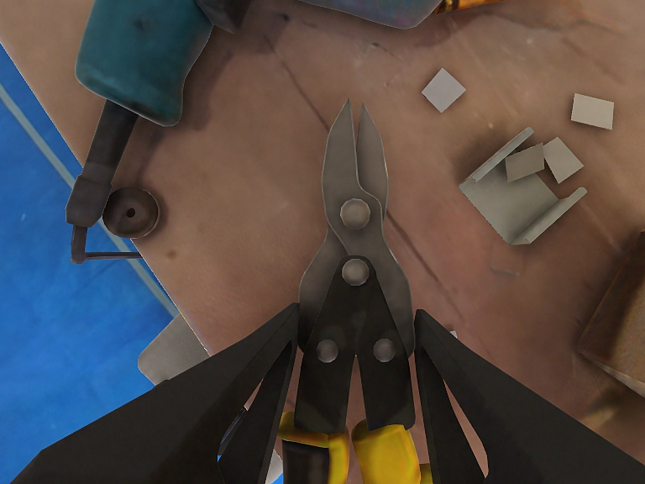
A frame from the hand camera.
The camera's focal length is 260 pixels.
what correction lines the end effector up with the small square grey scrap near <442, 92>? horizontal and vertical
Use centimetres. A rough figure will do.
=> Right: 5 centimetres, then up: 9 centimetres.
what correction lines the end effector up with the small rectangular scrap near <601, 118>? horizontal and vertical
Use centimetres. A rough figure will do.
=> Right: 15 centimetres, then up: 7 centimetres.
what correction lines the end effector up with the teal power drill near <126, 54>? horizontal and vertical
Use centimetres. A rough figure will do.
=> Left: 11 centimetres, then up: 10 centimetres.
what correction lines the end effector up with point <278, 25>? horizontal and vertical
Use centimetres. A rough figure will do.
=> Left: 5 centimetres, then up: 13 centimetres.
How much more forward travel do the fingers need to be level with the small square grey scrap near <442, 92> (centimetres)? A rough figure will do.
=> 10 centimetres.
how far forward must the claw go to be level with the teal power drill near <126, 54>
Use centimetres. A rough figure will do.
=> 7 centimetres.
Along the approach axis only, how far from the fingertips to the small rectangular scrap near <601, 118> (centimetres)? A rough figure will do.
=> 10 centimetres.
